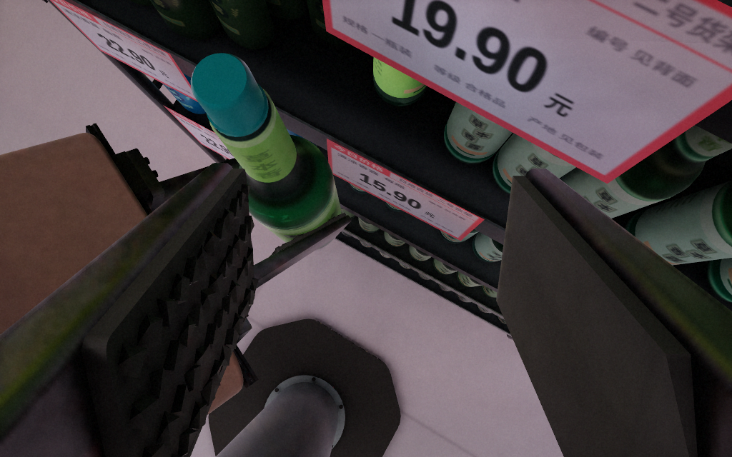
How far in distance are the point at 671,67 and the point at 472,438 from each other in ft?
4.430

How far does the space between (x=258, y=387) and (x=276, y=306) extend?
21.3 centimetres

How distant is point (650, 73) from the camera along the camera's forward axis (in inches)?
6.04

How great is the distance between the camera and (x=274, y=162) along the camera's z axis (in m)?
0.190

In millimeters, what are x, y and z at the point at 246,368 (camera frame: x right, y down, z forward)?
(-55, 65, 236)

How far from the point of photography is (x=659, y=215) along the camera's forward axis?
379 mm

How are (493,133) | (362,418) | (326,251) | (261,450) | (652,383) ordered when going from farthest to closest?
(326,251)
(362,418)
(261,450)
(493,133)
(652,383)

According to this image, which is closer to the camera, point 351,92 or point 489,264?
point 351,92

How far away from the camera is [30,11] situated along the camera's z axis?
1520mm

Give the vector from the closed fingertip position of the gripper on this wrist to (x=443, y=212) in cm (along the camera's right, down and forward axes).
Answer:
(6.4, -1.5, 34.4)

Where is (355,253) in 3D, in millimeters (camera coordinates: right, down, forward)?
(-29, 68, 1414)

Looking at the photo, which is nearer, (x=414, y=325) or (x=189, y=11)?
(x=189, y=11)

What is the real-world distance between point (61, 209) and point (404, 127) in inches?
11.48

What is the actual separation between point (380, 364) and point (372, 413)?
12.4 cm

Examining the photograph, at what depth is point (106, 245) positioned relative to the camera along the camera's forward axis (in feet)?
0.725

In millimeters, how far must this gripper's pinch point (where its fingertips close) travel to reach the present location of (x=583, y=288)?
41

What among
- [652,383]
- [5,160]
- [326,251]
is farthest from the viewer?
[326,251]

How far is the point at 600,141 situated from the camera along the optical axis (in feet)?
0.660

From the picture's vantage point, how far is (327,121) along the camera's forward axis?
0.447 meters

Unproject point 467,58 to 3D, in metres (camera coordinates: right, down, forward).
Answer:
(0.039, -0.065, 0.197)

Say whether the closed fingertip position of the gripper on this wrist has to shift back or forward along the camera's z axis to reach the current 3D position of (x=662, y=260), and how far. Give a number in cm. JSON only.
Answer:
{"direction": "back", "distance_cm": 3.7}

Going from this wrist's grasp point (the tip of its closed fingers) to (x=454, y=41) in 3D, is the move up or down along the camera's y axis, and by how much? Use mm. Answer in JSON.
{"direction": "up", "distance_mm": 71}

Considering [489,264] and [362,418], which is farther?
[362,418]

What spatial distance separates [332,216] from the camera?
0.973 feet

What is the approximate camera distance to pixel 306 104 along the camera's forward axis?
0.450 m

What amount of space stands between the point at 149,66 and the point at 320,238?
1.056 ft

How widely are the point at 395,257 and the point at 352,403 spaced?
0.533m
